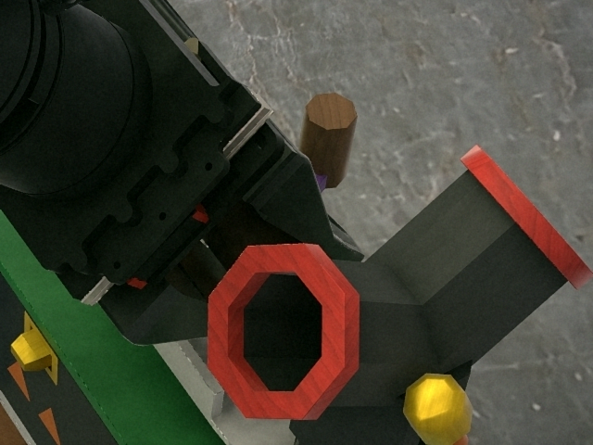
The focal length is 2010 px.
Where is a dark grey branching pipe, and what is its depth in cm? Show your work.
Position in the image: (422, 327)
Edge pixels: (255, 418), (508, 177)
Span in pixels = sqrt((508 - 255)^2 + (418 - 177)^2) = 349 px
True span ≈ 10.0 cm
Depth = focal length * true span / span in pixels = 2010 * 10.0 / 349 = 57.6 cm
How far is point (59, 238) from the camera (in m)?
0.59
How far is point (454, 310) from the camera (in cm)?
57.9
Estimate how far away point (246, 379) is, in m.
0.56
